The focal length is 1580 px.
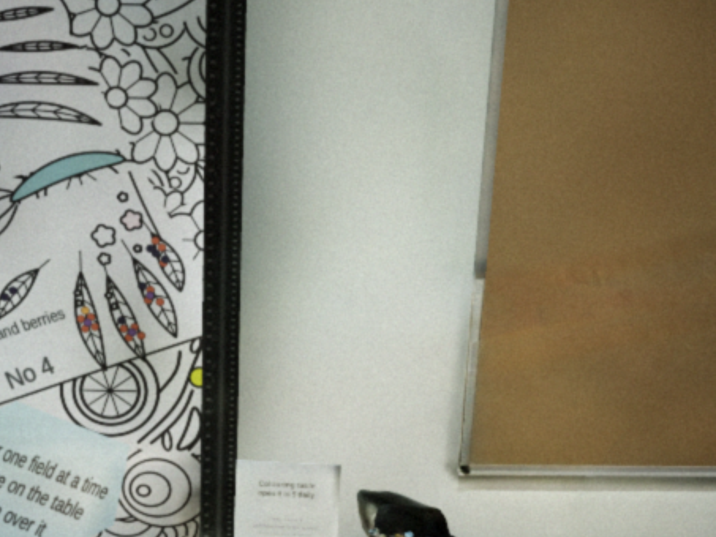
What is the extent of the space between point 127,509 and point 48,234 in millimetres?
531

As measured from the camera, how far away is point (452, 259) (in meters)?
2.723

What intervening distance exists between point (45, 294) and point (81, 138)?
11.43 inches

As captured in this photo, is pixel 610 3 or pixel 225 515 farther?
pixel 225 515

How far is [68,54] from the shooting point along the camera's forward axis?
8.248 feet

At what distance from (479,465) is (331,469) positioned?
13.26 inches

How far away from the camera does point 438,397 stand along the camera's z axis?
110.79 inches

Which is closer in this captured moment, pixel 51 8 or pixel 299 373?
pixel 51 8

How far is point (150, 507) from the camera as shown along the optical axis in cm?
281.8

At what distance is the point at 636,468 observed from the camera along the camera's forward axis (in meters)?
2.876

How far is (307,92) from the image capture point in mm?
2595

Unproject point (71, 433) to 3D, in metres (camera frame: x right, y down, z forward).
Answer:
(-0.500, 0.289, 2.751)

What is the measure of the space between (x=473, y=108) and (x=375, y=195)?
0.723ft

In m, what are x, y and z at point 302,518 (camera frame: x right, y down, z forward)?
(-0.094, 0.424, 2.664)

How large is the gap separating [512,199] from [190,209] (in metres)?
0.545

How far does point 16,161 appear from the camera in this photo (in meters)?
2.578

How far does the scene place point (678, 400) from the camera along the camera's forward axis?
2841mm

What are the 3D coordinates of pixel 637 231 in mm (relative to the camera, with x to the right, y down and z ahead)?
(483, -64, 2717)

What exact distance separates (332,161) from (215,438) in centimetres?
53.6

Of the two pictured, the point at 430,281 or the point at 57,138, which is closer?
the point at 57,138

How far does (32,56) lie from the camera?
2508mm
